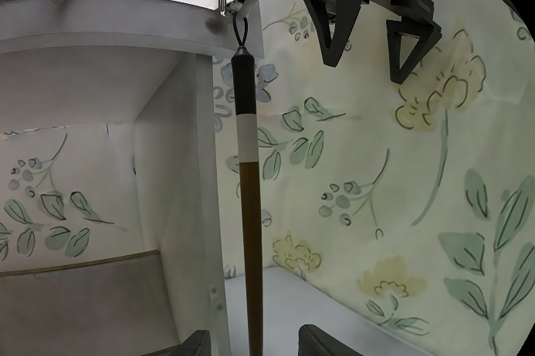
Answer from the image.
How far must the arm move sideways so the gripper is aligned with the spot at (379, 350)? Use a full sentence. Answer: To line the gripper up with the spot at (379, 350), it needs to move 6.8 inches to the right.
How far must the arm move sideways so the gripper is aligned with the spot at (280, 344)? Use a full sentence. Answer: To line the gripper up with the spot at (280, 344), it needs to move 2.0 inches to the right.
How far must the arm move sideways so the gripper is aligned with the spot at (201, 294)? Use a full sentence. Answer: To line the gripper up with the spot at (201, 294), it needs to move 1.2 inches to the left.
How far above or below the gripper's pointing line is the spot at (379, 350) in the wrist camera image? Use a full sentence. Answer: Relative to where the jaws point in the wrist view, the spot at (379, 350) is 6.6 inches down.
